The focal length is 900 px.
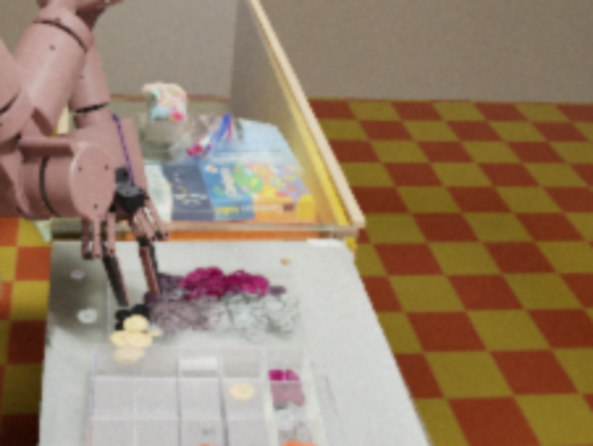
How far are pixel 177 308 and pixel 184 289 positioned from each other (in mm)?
44

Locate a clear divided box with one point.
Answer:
(127, 436)

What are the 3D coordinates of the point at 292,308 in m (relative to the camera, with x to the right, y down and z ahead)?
(-0.007, 0.108, 1.132)

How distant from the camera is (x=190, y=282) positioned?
1.13 meters

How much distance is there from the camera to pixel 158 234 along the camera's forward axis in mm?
1032

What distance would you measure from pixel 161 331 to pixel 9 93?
40.3 cm

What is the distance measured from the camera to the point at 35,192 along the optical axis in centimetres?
76.9

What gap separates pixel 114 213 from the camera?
993 mm

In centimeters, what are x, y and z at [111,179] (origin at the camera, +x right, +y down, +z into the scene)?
(-16.7, -3.8, 80.4)

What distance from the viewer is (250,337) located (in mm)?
1071

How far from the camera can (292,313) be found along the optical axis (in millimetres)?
1123

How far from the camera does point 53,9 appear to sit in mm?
899

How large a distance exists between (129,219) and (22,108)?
311 mm

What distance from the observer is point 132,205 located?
971mm
